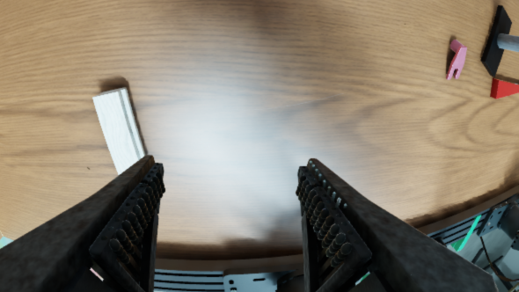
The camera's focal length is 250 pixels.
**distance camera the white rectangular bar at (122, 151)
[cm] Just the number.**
23.1

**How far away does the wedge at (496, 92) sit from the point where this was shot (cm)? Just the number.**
21.9

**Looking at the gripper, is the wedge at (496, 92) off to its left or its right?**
right

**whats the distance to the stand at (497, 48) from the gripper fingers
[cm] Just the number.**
39.6

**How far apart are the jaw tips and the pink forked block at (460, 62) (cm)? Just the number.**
30.3

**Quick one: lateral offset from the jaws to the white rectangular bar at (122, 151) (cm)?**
left 11.2

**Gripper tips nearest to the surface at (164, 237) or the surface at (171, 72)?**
surface at (171, 72)

